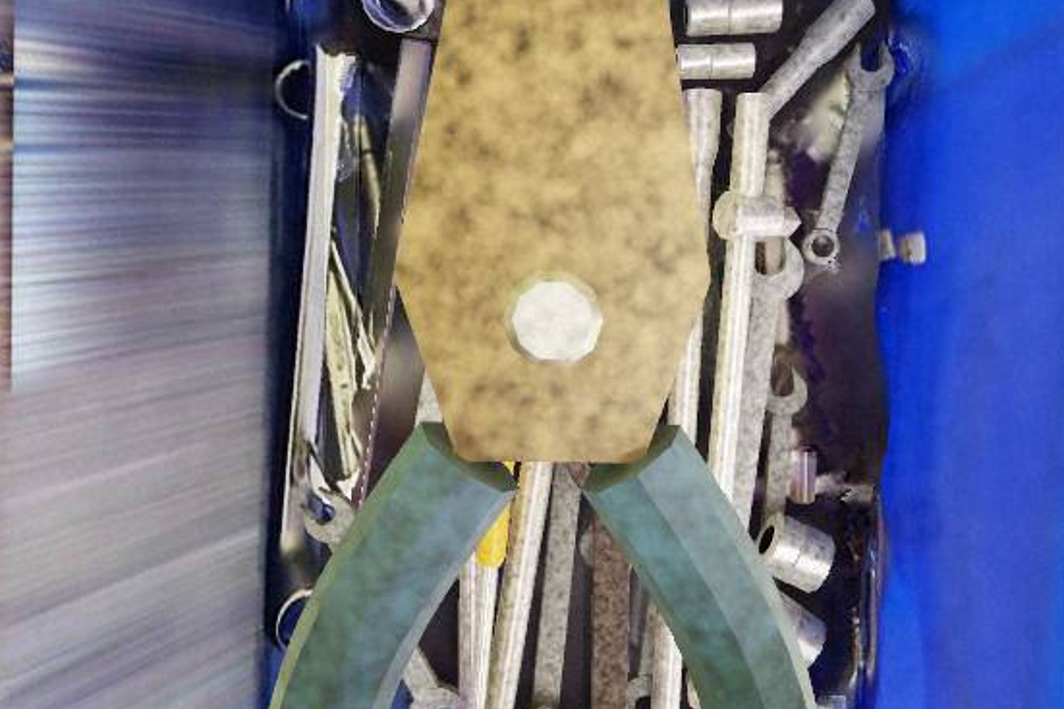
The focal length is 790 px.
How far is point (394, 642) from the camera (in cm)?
7.7
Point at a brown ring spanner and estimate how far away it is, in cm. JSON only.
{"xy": [607, 634], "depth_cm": 33.0}
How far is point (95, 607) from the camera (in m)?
0.226
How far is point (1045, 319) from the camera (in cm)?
23.2
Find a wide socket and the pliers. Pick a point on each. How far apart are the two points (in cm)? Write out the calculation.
Wide socket: at (804, 551), depth ≈ 31.2 cm
Pliers: at (574, 132), depth ≈ 7.3 cm
Difference in the image plane ≈ 13.4 cm
Depth difference = 31.2 - 7.3 = 23.9 cm
Straight-line distance = √(difference in the image plane² + depth difference²) = √(13.4² + 23.9²) = 27.4 cm
